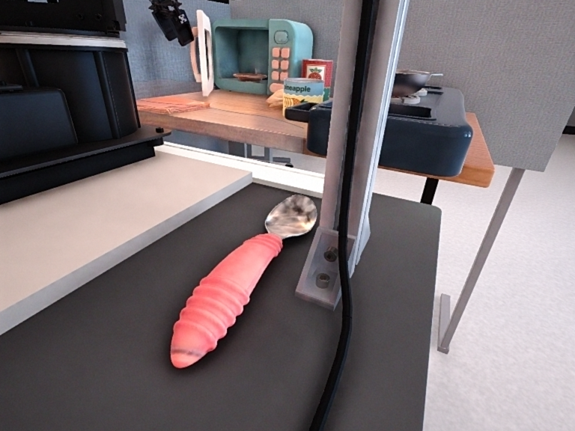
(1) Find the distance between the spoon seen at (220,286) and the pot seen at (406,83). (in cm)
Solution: ~37.2 cm
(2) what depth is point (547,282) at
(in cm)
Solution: ~123.3 cm
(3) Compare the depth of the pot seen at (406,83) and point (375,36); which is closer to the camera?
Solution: point (375,36)
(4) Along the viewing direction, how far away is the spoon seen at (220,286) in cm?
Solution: ~12.4 cm
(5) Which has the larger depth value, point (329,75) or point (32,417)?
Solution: point (329,75)
